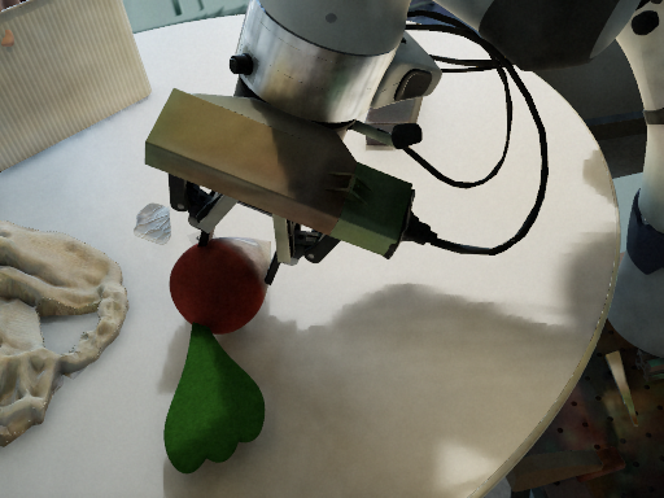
Taking depth into account, pixel (318, 406) and the plush radish at (230, 284) are 111mm apart.
The vector from pixel (129, 82) to pixel (153, 188) has a length of 210mm.
The plush radish at (230, 284) lies at roughly 495mm from the camera.
